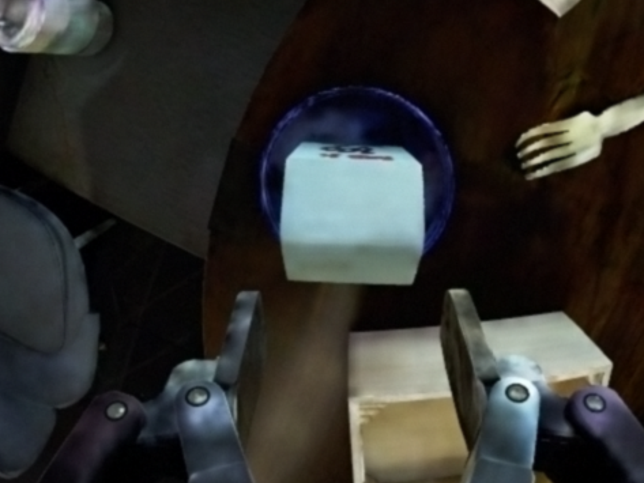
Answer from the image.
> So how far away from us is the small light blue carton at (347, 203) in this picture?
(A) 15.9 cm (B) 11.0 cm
(A)
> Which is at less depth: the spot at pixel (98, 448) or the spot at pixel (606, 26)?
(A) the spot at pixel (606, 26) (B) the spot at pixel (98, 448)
(B)
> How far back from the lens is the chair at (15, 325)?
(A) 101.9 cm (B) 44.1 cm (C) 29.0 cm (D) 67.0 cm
(A)
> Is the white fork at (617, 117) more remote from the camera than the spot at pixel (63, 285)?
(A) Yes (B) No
(B)
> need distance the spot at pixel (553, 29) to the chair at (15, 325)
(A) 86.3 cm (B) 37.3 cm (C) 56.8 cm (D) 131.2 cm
(D)
